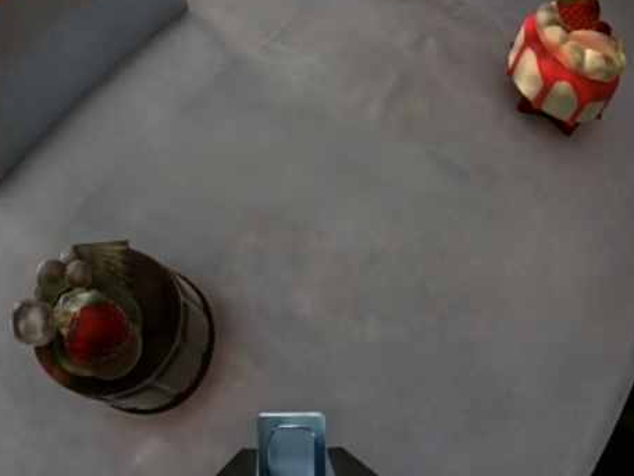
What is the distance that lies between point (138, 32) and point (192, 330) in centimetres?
20.2

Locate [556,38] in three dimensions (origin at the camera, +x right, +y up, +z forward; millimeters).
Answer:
(124, 101, 187)

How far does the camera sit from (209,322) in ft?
0.544

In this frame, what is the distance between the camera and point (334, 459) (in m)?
0.088

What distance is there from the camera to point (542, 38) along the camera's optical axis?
7.68 inches

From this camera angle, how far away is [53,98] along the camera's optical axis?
21.4cm

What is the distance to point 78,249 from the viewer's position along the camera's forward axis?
11.8 cm

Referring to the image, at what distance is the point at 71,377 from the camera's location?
0.116 meters

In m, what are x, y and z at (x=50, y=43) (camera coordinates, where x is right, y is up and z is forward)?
(-0.139, 0.106, 0.190)

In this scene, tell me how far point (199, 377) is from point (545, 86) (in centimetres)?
21.9

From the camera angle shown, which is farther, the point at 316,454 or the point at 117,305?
the point at 117,305

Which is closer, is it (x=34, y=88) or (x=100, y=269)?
(x=100, y=269)

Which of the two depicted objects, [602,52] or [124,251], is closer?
[124,251]

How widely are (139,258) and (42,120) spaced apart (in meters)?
0.151

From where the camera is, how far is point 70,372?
0.381 ft

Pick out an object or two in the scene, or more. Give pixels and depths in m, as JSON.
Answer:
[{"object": "strawberry cake", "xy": [551, 74], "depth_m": 0.198}, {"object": "chocolate cake", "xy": [143, 359], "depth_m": 0.121}]

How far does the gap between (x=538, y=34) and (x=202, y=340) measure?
0.731ft

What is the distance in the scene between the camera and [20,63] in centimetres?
18.0
